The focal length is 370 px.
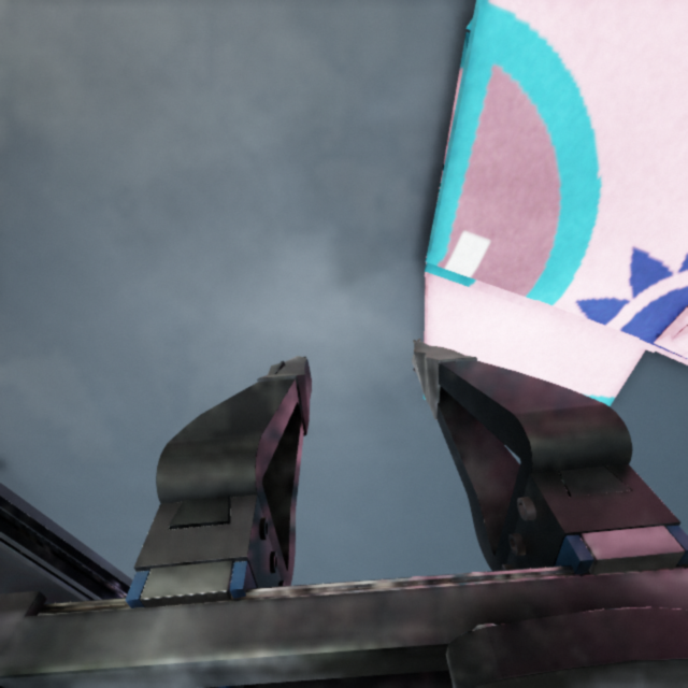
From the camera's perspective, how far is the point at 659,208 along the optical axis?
0.476 feet

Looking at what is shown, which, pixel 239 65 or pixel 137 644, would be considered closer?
pixel 137 644

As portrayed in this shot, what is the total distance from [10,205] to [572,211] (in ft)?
0.86

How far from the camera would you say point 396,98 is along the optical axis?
0.483 ft

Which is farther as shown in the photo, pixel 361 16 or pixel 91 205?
pixel 91 205

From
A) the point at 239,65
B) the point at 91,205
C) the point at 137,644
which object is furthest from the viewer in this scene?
the point at 91,205

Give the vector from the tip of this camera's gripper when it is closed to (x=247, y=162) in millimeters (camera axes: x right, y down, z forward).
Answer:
(-49, -86, 13)

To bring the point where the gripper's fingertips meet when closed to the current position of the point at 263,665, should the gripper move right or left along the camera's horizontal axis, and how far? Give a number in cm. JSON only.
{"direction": "left", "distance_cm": 1.8}

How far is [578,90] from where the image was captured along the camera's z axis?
13.0 centimetres

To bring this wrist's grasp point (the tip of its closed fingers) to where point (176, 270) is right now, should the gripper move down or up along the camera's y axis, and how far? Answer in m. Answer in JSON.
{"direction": "up", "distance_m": 0.043}

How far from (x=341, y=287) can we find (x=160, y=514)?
0.14 metres

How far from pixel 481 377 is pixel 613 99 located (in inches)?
4.61

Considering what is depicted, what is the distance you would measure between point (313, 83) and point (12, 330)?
0.722ft

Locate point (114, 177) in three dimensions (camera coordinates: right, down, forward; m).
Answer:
(-0.107, -0.078, 0.171)

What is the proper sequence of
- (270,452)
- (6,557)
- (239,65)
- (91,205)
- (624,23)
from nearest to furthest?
1. (270,452)
2. (624,23)
3. (239,65)
4. (91,205)
5. (6,557)

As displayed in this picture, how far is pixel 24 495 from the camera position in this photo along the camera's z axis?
0.29 m

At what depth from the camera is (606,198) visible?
0.14 meters

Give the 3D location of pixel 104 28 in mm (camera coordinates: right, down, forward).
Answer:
(-95, -125, 145)

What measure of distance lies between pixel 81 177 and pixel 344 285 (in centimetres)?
13.4

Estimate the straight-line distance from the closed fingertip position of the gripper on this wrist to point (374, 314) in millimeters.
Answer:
48

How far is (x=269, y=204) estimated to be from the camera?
0.17 meters

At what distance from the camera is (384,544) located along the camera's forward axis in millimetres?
281

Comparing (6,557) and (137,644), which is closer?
(137,644)

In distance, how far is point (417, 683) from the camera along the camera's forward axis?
66 millimetres

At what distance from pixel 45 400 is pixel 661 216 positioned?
0.35 m

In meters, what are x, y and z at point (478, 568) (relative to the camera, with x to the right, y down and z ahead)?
(0.105, 0.174, 0.285)

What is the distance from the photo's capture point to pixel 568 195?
0.478 feet
